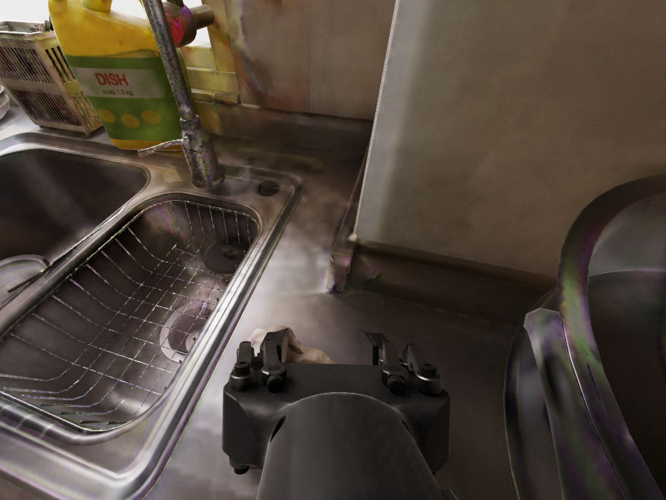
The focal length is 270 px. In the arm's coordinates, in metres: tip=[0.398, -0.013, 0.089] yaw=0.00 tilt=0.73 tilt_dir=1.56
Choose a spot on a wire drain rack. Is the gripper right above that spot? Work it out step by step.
Wire drain rack: pixel (16, 324)
Where the gripper would land: (321, 344)
Error right in the image ≈ -0.311 m
Error up in the image ≈ 0.022 m
Image right, in the arm's axes = (cos(yaw), sin(yaw)) = (cos(0.00), sin(0.00)) = (1.000, 0.000)
Image up, in the arm's axes = (-sin(yaw), cos(yaw)) = (0.000, 1.000)
Move = error right × image right + error up × image up = -0.311 × (1.000, 0.000) + 0.022 × (0.000, 1.000) = (-0.311, 0.022) m
Target = tip + move = (0.398, -0.013) + (-0.311, 0.022) = (0.087, 0.009) m
Length of the move = √((-0.311)² + 0.022²) = 0.312 m
Lined up (within 0.02 m)? 0.312 ≥ 0.02, so no
